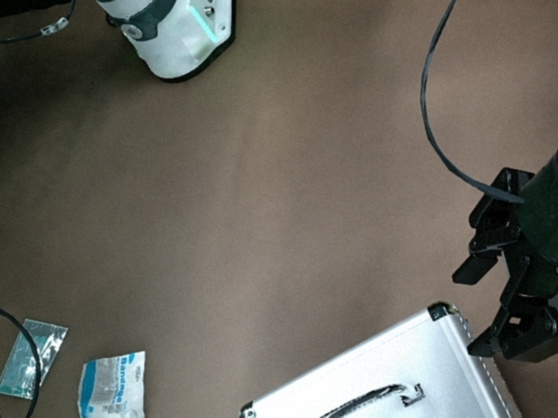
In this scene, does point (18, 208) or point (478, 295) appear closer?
point (478, 295)

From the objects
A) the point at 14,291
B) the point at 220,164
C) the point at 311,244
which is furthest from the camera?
the point at 14,291

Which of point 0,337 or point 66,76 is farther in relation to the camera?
point 66,76

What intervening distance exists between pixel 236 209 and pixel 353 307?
10.00 inches

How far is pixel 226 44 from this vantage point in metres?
1.334

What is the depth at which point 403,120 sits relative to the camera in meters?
1.105

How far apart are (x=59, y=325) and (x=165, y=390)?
23.8cm

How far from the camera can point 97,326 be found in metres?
1.194

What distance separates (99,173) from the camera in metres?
1.346

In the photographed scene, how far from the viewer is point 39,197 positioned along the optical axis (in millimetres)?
1388

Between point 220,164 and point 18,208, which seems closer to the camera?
point 220,164

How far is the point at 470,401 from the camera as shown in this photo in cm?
72.4

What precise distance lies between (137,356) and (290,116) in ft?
1.340

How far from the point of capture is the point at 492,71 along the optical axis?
1073 mm

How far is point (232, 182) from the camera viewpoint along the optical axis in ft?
3.935

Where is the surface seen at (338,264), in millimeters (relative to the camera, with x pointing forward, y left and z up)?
(1048, -77, -72)

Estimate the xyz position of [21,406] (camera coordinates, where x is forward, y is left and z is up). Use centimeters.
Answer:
(119.2, 37.2, -28.7)

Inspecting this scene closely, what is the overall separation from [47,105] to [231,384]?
2.330 ft

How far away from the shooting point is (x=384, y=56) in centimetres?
117.4

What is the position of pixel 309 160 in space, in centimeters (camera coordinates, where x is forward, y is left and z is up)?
(115.1, -4.3, 6.9)

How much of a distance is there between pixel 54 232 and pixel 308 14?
53.8 centimetres

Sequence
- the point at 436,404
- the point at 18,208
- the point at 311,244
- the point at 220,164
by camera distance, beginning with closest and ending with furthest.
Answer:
the point at 436,404
the point at 311,244
the point at 220,164
the point at 18,208

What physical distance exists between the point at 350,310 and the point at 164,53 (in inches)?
21.77
